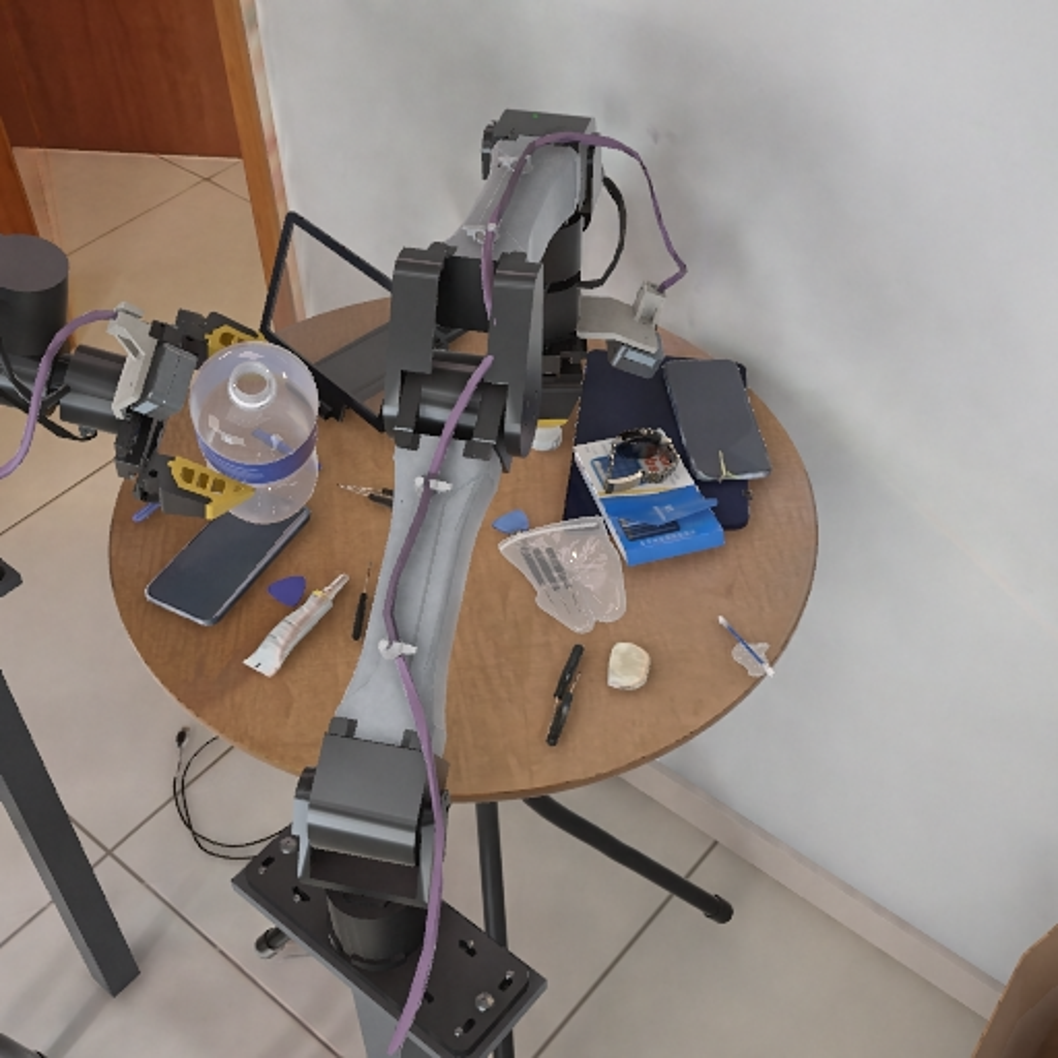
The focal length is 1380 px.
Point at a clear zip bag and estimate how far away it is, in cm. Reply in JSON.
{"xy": [567, 567], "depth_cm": 110.9}
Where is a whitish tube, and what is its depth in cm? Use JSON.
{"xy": [315, 608], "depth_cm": 108.3}
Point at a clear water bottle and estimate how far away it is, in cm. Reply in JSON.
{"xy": [253, 420], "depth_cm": 91.7}
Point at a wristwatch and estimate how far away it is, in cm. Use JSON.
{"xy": [647, 449], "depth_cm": 116.2}
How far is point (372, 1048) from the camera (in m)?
1.009
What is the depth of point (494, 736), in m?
1.013
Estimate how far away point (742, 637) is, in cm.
107.5
